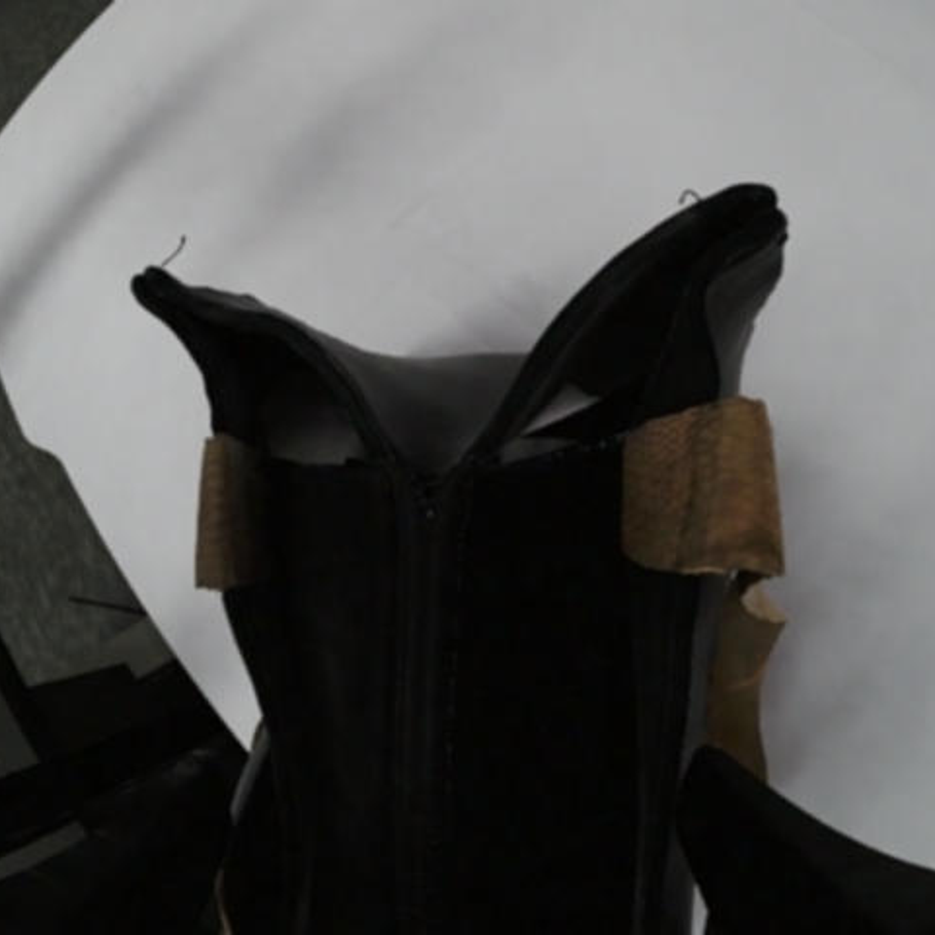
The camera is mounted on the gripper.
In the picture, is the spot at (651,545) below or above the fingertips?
above
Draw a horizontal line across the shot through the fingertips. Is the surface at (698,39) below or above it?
above
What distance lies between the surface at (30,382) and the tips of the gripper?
42.6 cm
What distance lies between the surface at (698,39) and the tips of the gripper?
38.8 cm
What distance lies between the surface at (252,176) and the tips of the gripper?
35.0 cm
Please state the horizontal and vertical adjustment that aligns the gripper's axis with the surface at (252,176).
left by 12.3 cm, up by 20.4 cm
